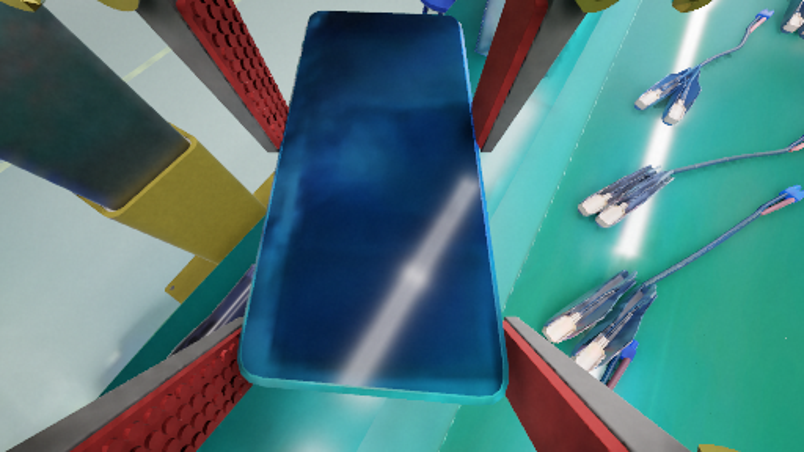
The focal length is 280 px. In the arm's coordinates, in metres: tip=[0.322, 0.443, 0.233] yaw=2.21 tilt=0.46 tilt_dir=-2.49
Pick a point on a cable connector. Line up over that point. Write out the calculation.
Cable connector: pixel (599, 302)
Spot straight below the gripper: (395, 338)
Offset right in the picture ~ 0.234 m
Offset up in the picture ~ 0.040 m
Picture right, in the arm's axes = (cos(yaw), sin(yaw)) = (cos(2.21), sin(2.21)) = (-0.597, 0.803)
Picture up, in the arm's axes = (-sin(yaw), cos(yaw)) = (-0.803, -0.597)
Move = offset right * picture right + offset up * picture up = 0.234 * (-0.597, 0.803) + 0.040 * (-0.803, -0.597) = (-0.172, 0.164) m
New position = tip + move = (0.322, 0.443) + (-0.172, 0.164) = (0.150, 0.607) m
Distance to move = sqrt((-0.172)**2 + 0.164**2) = 0.238 m
Lined up before the move (within 0.02 m)? 0.238 >= 0.02, so no
